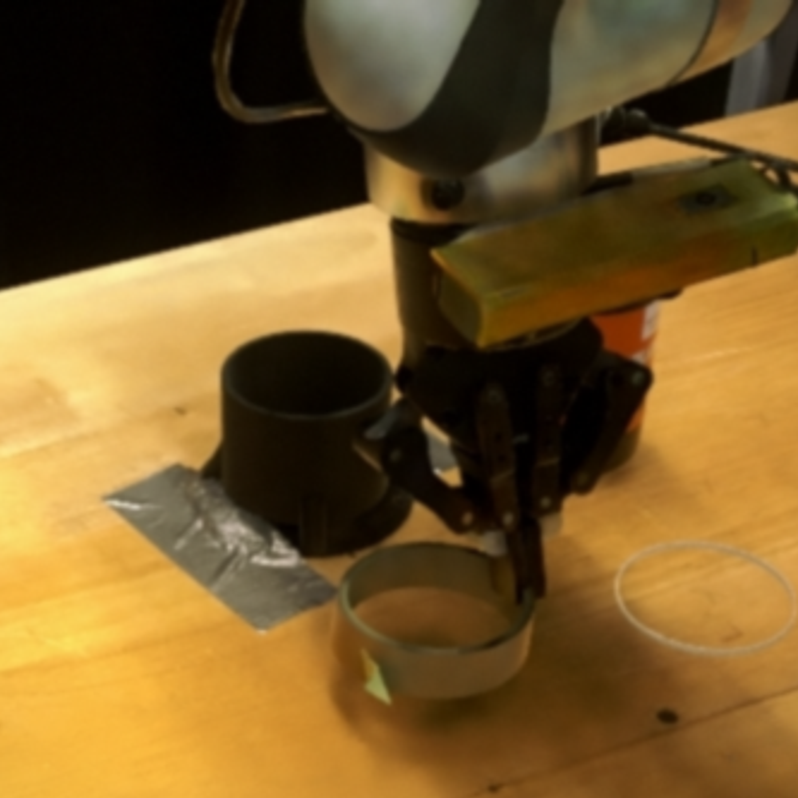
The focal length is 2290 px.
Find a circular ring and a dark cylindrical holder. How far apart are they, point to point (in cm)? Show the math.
Circular ring: at (415, 667), depth: about 93.4 cm
Dark cylindrical holder: at (267, 478), depth: about 105.4 cm
Gap across the image: about 9.6 cm
Depth gap = 105.4 - 93.4 = 12.0 cm
Straight-line distance = sqrt(gap across the image^2 + depth gap^2) = sqrt(9.6^2 + 12.0^2) = 15.4 cm
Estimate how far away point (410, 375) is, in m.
0.923
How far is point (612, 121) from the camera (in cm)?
99.4
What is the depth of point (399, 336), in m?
1.210
